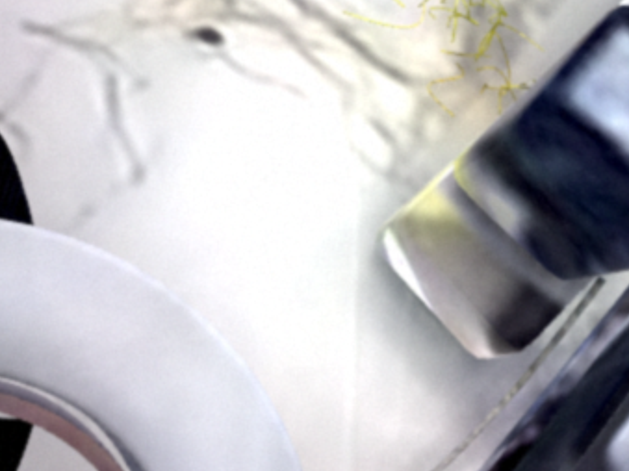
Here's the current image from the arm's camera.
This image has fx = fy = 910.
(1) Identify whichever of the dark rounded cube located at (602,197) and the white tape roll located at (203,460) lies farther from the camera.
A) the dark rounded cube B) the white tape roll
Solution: A
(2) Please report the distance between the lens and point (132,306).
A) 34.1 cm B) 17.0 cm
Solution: B
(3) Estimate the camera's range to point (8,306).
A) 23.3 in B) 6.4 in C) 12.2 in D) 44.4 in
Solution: B
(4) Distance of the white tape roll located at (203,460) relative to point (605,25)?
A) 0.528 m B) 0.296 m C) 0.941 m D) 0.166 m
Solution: D
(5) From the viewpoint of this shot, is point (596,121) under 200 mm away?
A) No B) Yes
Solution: A
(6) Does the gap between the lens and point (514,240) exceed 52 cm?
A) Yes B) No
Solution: B
